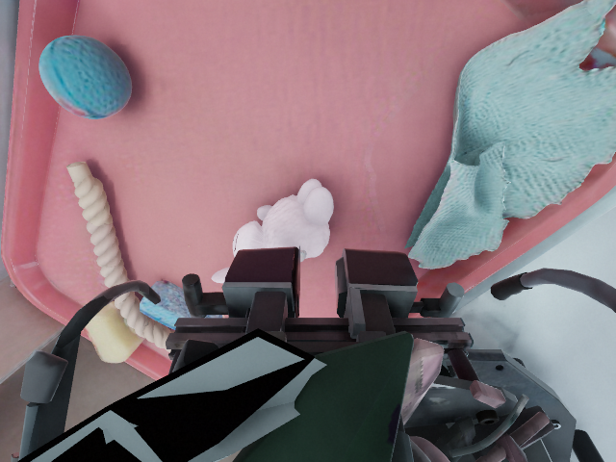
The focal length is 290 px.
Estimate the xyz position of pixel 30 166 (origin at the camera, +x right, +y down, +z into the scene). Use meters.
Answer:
(-0.204, -0.048, 0.216)

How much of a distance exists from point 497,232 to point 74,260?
13.26 inches

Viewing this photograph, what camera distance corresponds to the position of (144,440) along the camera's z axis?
1.31 inches

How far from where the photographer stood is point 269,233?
172mm

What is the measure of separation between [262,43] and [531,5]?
0.410ft

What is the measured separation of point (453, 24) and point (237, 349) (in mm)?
169

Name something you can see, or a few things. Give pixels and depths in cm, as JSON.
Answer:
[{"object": "blue ball", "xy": [102, 81], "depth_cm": 15.3}, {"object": "teal cloth", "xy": [514, 118], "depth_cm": 14.9}, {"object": "cream twisted rope", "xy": [107, 238], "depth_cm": 22.8}]

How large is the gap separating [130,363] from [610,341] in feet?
1.39

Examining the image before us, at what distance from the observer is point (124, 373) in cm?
33.6

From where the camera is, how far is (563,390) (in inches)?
10.09

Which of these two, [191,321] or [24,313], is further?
[24,313]

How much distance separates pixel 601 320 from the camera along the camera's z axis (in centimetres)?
21.9

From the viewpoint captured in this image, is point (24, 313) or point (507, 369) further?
point (24, 313)

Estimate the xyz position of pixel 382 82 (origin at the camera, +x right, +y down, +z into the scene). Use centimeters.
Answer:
(3.9, -7.8, 15.5)

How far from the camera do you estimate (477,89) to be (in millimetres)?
147

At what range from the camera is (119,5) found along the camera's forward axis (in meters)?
0.16

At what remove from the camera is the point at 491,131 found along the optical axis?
0.507 feet

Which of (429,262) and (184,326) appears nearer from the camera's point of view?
(184,326)
